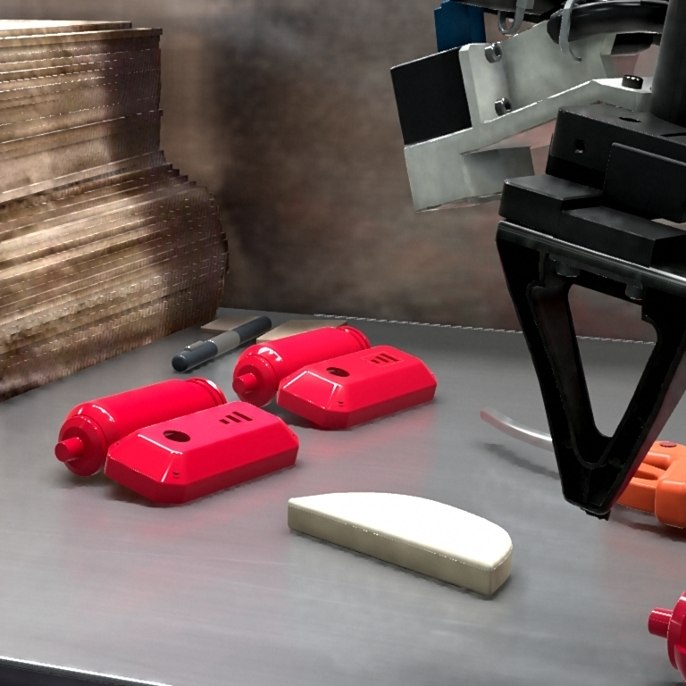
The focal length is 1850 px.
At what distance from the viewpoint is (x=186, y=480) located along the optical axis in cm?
72.4

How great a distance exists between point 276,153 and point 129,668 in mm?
615

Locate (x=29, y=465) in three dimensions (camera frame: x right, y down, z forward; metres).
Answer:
(-0.132, 0.052, 0.781)

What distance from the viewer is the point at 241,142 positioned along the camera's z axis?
1137mm

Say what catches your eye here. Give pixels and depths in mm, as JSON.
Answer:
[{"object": "cream half-moon block", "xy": [467, 552], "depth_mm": 627}]

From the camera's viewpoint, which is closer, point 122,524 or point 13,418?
point 122,524

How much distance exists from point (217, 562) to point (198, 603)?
1.74 inches

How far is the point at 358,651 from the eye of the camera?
0.569 metres

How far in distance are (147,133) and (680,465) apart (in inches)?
19.44

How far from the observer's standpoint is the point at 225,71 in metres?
1.132

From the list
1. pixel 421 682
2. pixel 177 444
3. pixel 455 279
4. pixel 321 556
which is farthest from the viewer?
pixel 455 279

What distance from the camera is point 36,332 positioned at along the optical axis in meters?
0.922

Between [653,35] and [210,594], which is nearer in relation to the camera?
[653,35]

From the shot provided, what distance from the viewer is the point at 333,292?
113.1 cm

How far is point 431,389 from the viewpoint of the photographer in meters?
0.905

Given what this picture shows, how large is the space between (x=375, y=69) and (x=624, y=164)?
64.2 centimetres

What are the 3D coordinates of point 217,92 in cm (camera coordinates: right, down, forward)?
(-7.7, -15.4, 113.7)

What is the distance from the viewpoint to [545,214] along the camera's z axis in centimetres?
46.2
